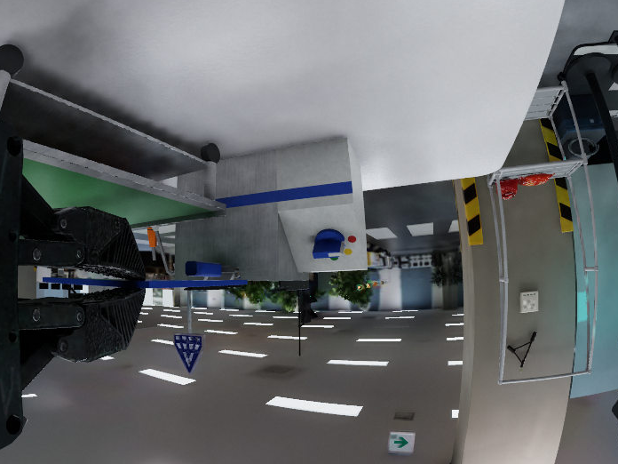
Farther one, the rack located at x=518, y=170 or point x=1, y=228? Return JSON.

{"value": "rack located at x=518, y=170"}

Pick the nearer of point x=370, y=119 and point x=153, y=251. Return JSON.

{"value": "point x=370, y=119"}

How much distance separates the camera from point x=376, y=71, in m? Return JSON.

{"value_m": 0.218}

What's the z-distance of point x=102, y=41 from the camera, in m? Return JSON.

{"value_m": 0.150}

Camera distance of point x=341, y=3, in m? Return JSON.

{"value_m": 0.151}

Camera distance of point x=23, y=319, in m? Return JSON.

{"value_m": 0.070}

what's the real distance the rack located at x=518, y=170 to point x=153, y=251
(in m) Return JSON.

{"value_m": 1.719}

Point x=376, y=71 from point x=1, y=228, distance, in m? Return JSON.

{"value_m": 0.234}

